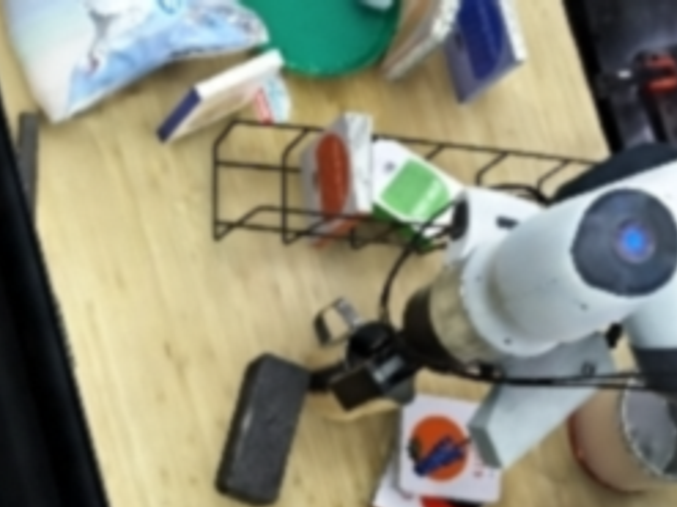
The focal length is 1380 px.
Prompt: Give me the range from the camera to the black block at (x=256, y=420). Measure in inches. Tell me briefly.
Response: Roughly 46.3 inches from the viewpoint.

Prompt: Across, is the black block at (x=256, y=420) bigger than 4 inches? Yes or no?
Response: No

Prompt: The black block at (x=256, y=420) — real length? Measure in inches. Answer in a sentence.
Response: That's around 5.1 inches.

